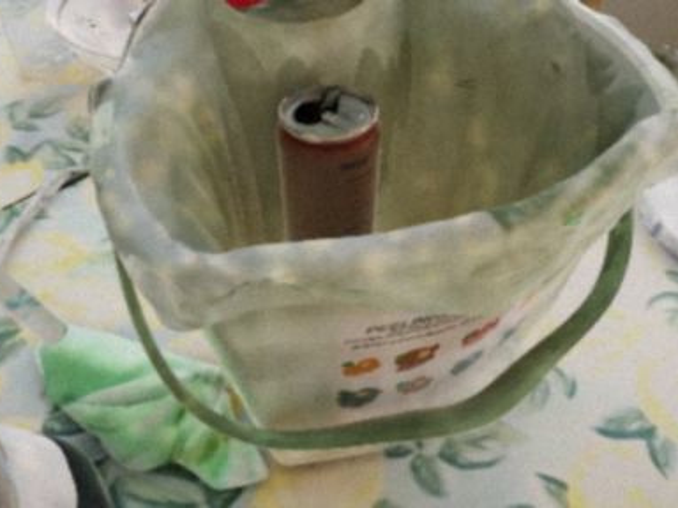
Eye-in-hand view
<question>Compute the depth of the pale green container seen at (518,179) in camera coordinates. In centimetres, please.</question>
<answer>~40.4 centimetres</answer>
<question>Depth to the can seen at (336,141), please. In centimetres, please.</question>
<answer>~30.8 centimetres</answer>
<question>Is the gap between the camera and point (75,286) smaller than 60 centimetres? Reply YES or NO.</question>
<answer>YES</answer>
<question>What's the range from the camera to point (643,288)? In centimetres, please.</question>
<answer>~49.0 centimetres</answer>
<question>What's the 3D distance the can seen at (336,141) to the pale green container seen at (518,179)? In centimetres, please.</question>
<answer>~15.3 centimetres</answer>
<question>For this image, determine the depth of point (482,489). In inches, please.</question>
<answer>~14.8 inches</answer>
